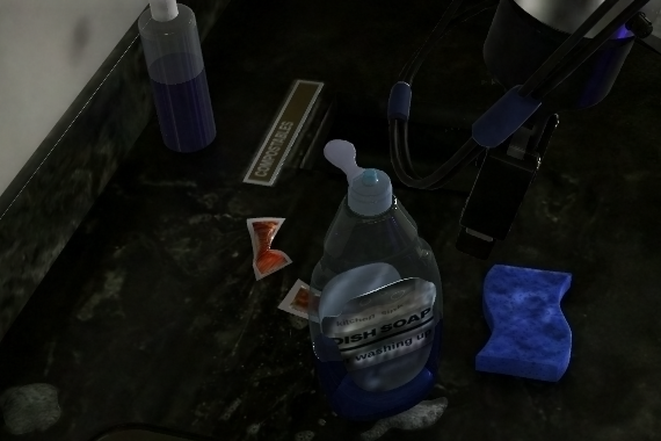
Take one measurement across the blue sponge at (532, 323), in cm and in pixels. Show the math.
True size: about 7.4 cm
Edges: (484, 319), (569, 327)
Size in the image = sqrt((569 - 484)^2 + (327 - 319)^2) = 85 px
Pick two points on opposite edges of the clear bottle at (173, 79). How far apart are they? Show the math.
True size: about 5.6 cm
Edges: (150, 84), (205, 73)
Size in the image = sqrt((205 - 150)^2 + (84 - 73)^2) = 56 px
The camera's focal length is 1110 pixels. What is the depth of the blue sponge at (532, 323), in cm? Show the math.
Distance from the camera = focal length * true size / size in the image = 1110 * 7.4 / 85 = 96.6 cm
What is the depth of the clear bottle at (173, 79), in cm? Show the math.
Distance from the camera = focal length * true size / size in the image = 1110 * 5.6 / 56 = 111.0 cm
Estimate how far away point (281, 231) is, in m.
1.08
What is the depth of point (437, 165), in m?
1.36
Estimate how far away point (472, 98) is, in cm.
121.7
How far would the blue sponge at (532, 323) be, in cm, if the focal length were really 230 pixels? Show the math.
Distance from the camera = focal length * true size / size in the image = 230 * 7.4 / 85 = 20.0 cm
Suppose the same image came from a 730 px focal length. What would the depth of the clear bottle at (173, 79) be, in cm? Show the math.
Distance from the camera = focal length * true size / size in the image = 730 * 5.6 / 56 = 73.0 cm
